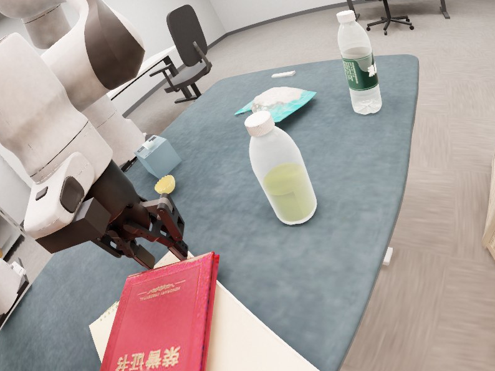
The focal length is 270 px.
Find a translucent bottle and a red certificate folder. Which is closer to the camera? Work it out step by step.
Translucent bottle: at (289, 169), depth ~ 29.9 cm
Red certificate folder: at (143, 350), depth ~ 26.6 cm
Depths: 26.6 < 29.9
Closer to the camera: red certificate folder
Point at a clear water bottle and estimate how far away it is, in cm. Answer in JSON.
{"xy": [348, 46], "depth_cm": 37.5}
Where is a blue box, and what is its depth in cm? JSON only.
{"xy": [164, 153], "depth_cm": 60.8}
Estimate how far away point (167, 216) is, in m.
0.295
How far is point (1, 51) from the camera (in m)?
0.155
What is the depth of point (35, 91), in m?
0.186
